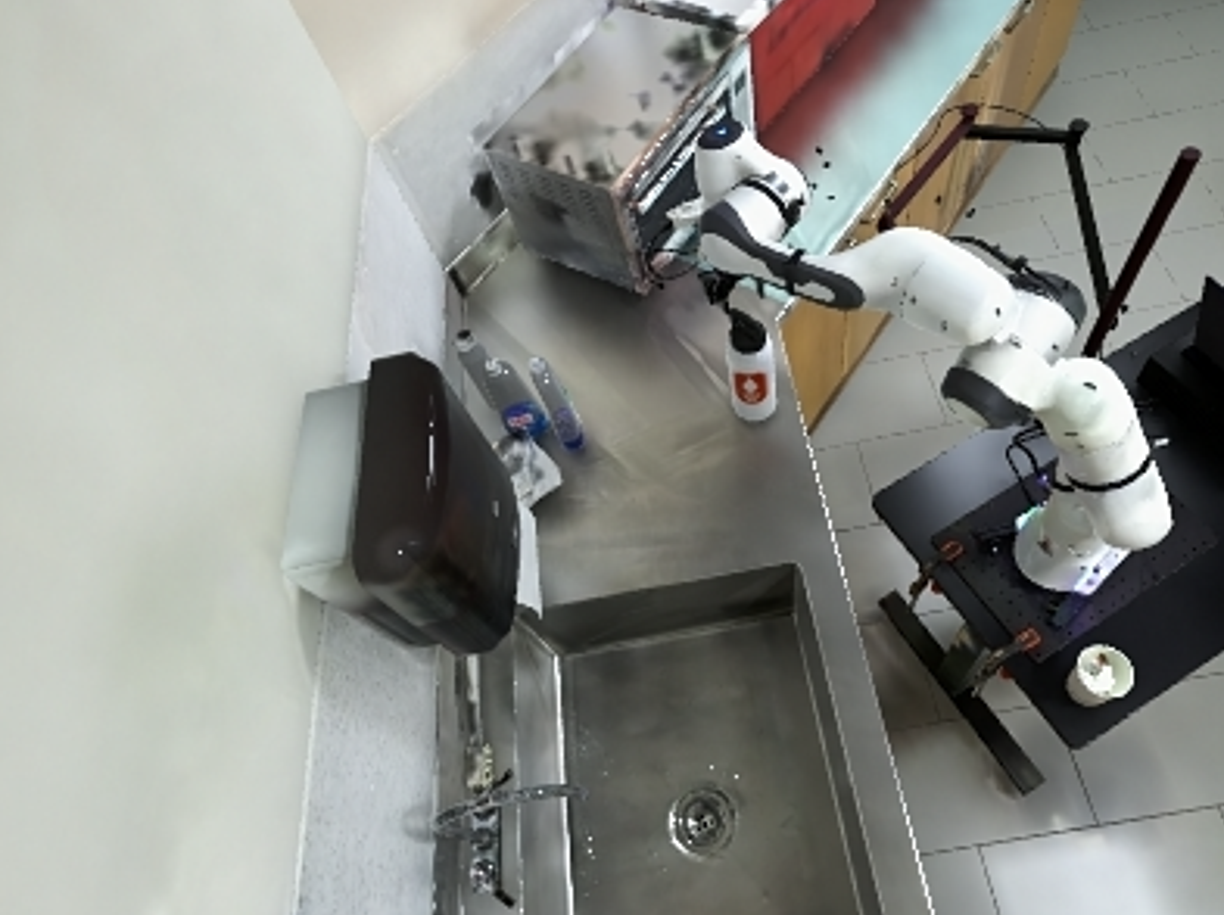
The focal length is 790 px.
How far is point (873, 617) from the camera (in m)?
2.297
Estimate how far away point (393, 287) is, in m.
1.532
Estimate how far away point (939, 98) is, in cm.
209.0
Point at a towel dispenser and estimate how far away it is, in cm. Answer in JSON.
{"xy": [422, 483], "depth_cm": 100.7}
